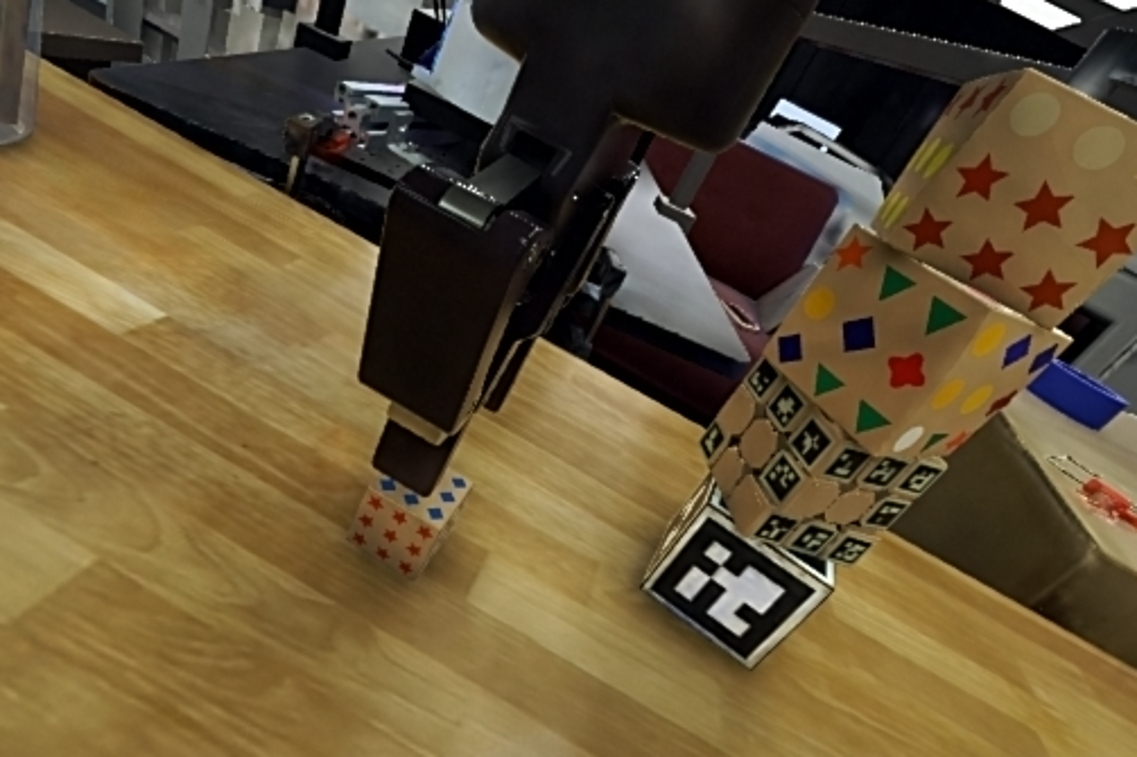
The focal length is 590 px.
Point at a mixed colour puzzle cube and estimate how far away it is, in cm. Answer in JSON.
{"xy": [905, 358], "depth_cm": 18.5}
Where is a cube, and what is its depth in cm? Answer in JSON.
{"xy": [805, 473], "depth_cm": 20.9}
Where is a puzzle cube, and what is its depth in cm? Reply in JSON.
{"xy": [1056, 199], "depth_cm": 16.8}
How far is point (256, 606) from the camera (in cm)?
18.6
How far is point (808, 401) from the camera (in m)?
0.216
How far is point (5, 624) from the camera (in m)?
0.155
